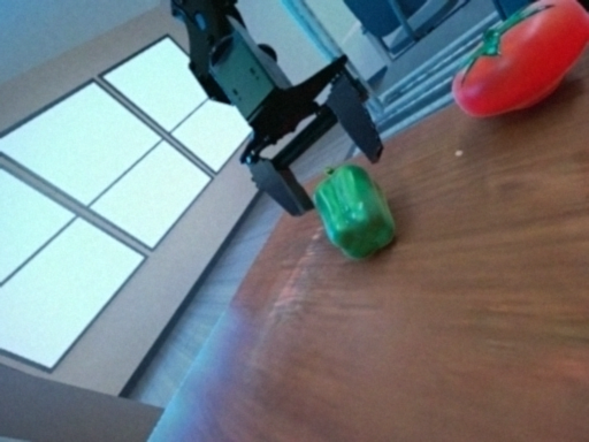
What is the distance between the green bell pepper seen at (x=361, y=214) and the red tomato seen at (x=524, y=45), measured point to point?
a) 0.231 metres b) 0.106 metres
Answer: b) 0.106 metres
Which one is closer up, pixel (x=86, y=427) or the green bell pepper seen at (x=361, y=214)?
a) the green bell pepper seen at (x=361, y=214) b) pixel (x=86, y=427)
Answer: a) the green bell pepper seen at (x=361, y=214)
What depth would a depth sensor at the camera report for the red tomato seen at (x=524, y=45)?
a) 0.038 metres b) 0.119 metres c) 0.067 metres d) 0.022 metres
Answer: b) 0.119 metres
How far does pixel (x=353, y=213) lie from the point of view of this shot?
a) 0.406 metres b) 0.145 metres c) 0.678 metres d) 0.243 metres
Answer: b) 0.145 metres
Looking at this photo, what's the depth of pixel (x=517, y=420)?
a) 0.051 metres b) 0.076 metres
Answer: b) 0.076 metres
